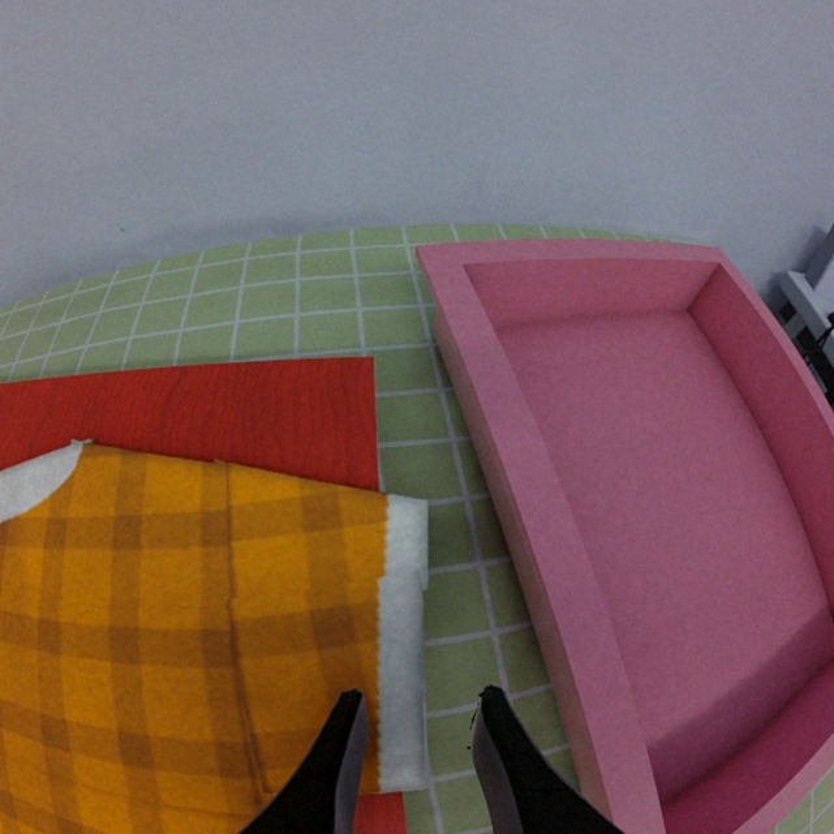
Centering the claw on point (510, 207) means moving it 89 mm right and 207 mm up.
The up/down offset of point (292, 726) from the tool axis, in the tool frame, is 22 mm down.
The forward distance from the fingertips along the tool axis to point (292, 726) is 5 mm.
Only counting the approach direction, point (510, 207) is forward of the fingertip plane by 340 mm.
Aligning the claw with point (589, 791) in the gripper's own frame takes 86 mm right and 122 mm down.
Aligning the TCP with point (292, 726) requires a shift to the left.
